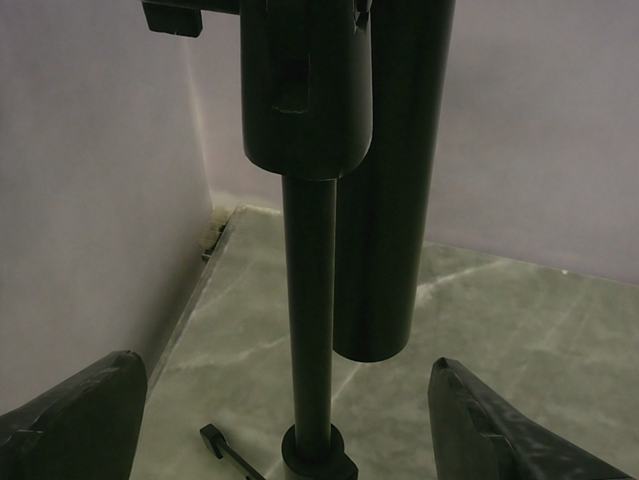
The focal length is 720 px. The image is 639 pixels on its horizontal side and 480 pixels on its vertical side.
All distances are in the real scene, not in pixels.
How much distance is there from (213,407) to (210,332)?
0.165ft

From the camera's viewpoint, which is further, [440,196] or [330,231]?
[440,196]

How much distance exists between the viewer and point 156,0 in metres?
0.11

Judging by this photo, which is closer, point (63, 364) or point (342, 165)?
point (342, 165)

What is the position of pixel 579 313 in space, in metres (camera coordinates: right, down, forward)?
(0.160, 0.045, 0.439)

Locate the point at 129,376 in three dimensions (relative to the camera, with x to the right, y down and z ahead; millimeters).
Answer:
(-37, 26, 138)

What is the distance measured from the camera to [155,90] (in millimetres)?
413

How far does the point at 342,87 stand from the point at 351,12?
1.1 cm

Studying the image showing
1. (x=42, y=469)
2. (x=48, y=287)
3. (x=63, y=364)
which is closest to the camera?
(x=42, y=469)

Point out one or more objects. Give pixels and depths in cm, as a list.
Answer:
- black tripod stand (324,106): 10.6 cm

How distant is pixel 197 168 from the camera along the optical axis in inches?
19.40

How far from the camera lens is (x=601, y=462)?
89mm

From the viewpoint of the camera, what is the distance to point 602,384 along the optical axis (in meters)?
0.41

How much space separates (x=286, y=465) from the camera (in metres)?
0.21

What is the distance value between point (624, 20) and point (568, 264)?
0.17 meters

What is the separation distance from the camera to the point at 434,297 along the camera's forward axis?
17.63 inches

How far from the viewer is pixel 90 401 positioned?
0.385ft

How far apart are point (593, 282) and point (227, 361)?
235mm
